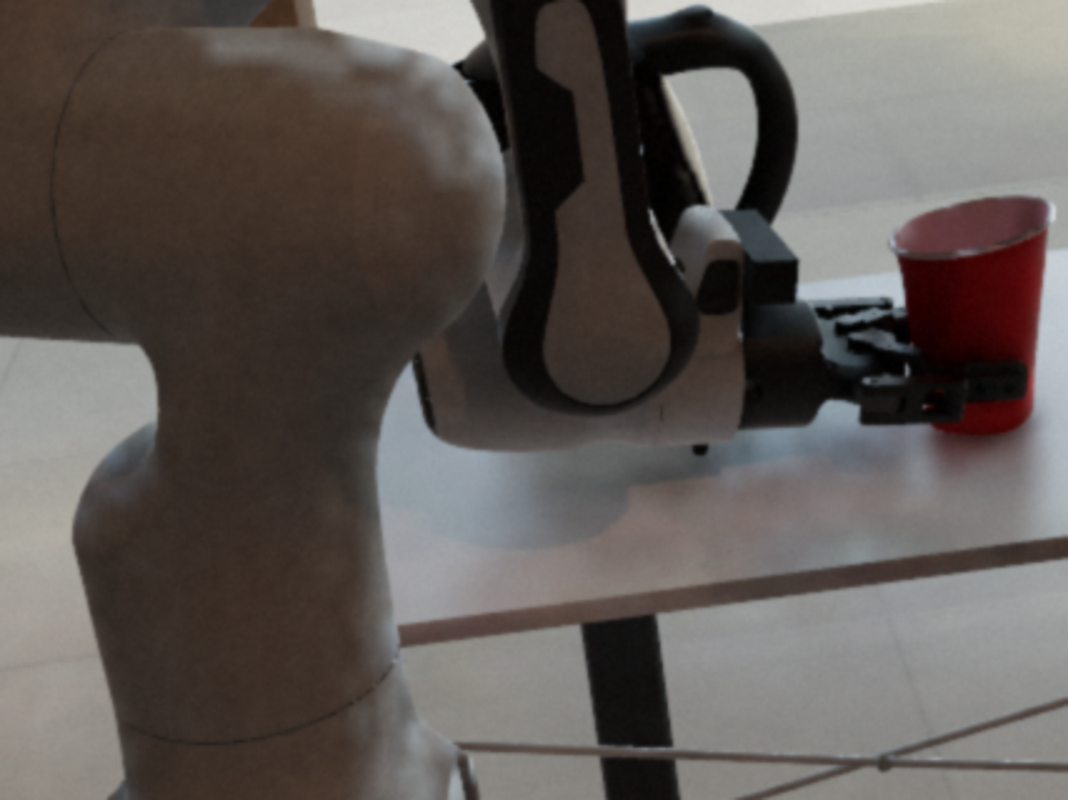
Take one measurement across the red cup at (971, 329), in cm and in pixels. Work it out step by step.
Real size ≈ 13.9 cm
Opposite edges: (971, 200), (971, 434)
Size in the image = 434 - 200 = 234 px
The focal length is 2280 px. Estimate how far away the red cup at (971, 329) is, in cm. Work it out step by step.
Distance = focal length · real size / size in the image = 2280 · 13.9 / 234 = 135.4 cm
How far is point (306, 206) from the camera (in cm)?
70.9
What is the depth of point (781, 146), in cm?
143.2
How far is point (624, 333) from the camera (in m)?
1.114
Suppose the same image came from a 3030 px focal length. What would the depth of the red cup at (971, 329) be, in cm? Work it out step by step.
Distance = focal length · real size / size in the image = 3030 · 13.9 / 234 = 180.0 cm
